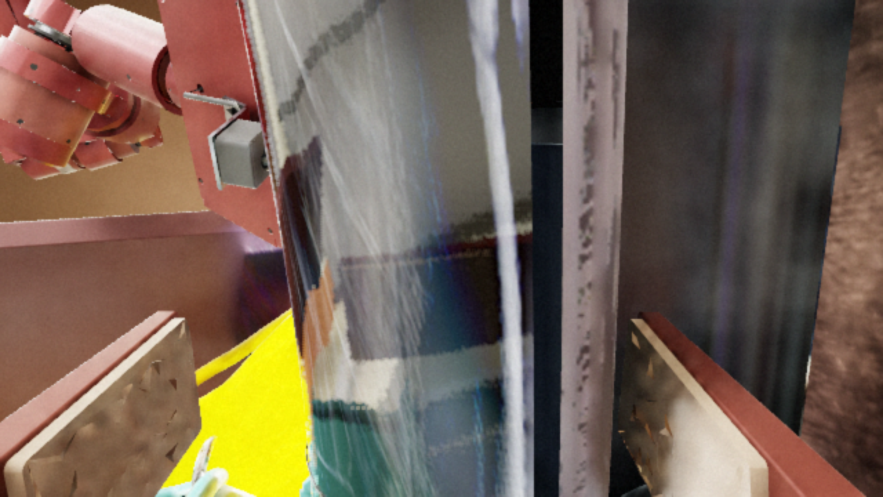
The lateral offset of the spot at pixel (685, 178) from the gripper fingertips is 7.9 centimeters right.
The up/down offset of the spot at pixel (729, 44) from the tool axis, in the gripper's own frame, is 6.1 centimeters up.
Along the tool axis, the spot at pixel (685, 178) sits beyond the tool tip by 7.5 centimeters.
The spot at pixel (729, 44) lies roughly 13.1 centimeters from the fingertips.
